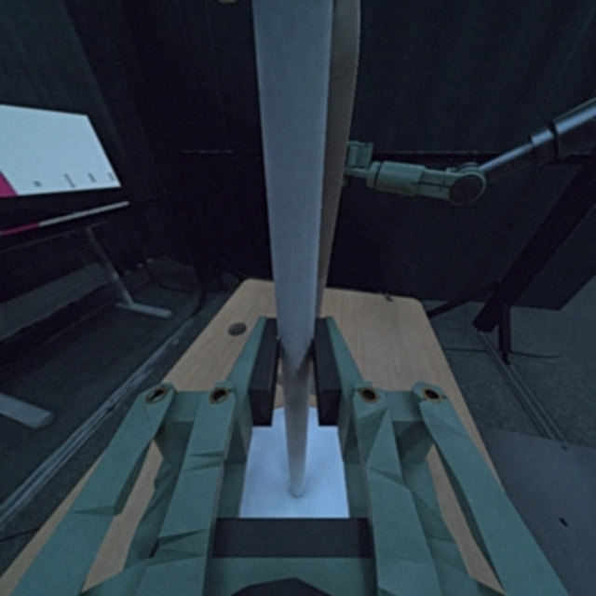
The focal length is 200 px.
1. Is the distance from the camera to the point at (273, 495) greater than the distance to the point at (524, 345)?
No.
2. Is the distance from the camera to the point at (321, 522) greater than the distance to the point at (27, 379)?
No.
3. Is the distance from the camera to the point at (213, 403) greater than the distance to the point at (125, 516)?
No.
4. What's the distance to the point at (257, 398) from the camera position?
The camera is 7.3 cm from the point at (257, 398).
